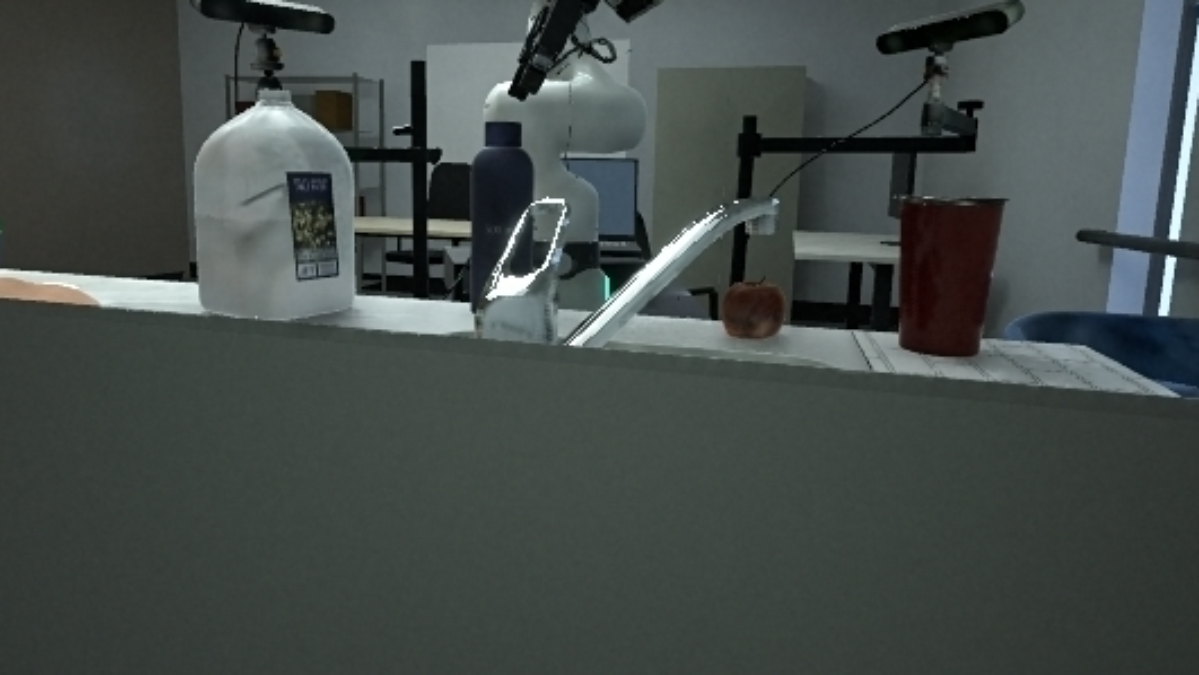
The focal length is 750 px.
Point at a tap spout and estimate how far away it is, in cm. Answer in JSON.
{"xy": [631, 299], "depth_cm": 45.3}
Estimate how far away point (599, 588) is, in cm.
23.6
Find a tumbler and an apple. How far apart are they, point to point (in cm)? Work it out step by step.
Tumbler: pixel (956, 251), depth ≈ 66.5 cm
Apple: pixel (755, 319), depth ≈ 75.0 cm
Gap across the image ≈ 16.9 cm
Depth gap = 75.0 − 66.5 = 8.5 cm
Straight-line distance = √(gap across the image² + depth gap²) = √(16.9² + 8.5²) = 18.9 cm
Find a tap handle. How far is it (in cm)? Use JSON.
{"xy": [529, 308], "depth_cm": 40.4}
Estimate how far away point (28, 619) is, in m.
0.31
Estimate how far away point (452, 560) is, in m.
0.25
